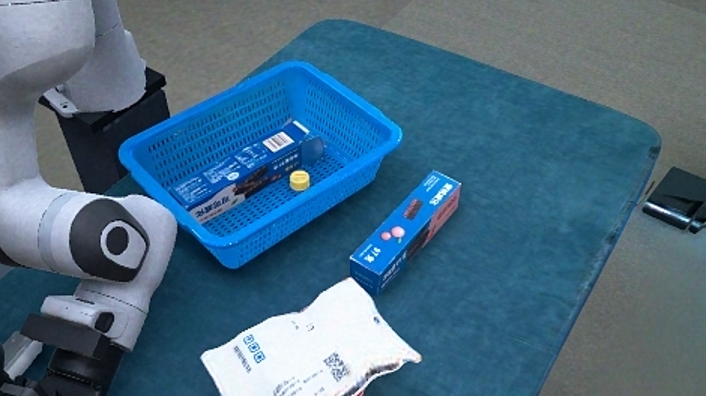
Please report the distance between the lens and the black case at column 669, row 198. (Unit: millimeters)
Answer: Approximately 2157 mm
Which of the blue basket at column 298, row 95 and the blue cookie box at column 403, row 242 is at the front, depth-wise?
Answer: The blue cookie box
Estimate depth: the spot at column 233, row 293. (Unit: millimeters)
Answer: Approximately 1028 mm
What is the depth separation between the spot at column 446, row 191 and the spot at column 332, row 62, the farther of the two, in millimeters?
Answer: Approximately 314 mm
